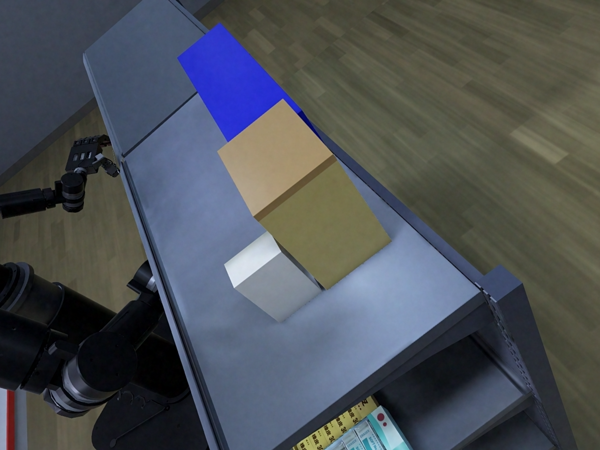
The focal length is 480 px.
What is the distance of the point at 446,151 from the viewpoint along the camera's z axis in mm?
2174

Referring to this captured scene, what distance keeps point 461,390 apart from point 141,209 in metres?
0.588

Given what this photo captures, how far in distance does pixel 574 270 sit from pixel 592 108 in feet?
2.427

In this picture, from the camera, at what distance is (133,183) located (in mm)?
870

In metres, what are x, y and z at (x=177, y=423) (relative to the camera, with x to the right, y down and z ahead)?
(-0.403, 0.655, 1.571)

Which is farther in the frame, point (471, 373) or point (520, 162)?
point (520, 162)

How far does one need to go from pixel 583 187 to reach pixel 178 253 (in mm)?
1640

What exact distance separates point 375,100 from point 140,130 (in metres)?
1.859

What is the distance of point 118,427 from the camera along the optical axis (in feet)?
5.538

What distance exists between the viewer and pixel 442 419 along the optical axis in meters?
0.706

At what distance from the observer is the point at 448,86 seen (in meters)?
2.391

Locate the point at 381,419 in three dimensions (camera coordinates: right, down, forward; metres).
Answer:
(0.122, 0.293, 0.717)

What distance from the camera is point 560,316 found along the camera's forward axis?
1.566 meters

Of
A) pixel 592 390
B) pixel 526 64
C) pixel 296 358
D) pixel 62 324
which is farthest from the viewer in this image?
pixel 526 64

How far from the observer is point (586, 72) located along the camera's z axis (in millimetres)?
2033

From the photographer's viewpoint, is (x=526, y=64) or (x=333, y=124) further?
(x=333, y=124)

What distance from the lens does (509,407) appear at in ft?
2.220
